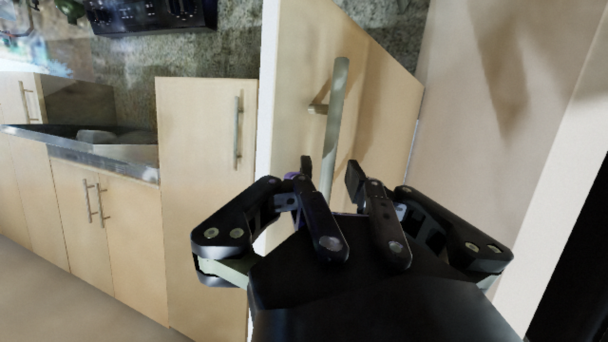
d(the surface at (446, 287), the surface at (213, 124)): 68 cm.
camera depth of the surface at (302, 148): 19 cm.
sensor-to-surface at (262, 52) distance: 15 cm.
